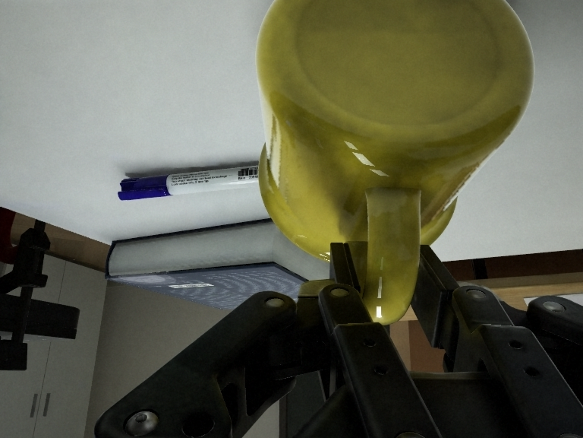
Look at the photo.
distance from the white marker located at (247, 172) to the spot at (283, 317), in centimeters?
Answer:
20.1cm
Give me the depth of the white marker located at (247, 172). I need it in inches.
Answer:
11.9in
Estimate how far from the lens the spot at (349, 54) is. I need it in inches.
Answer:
5.2in
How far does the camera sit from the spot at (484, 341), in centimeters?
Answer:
9.5cm
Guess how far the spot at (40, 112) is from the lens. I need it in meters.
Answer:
0.251m
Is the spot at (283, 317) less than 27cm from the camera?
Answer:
yes
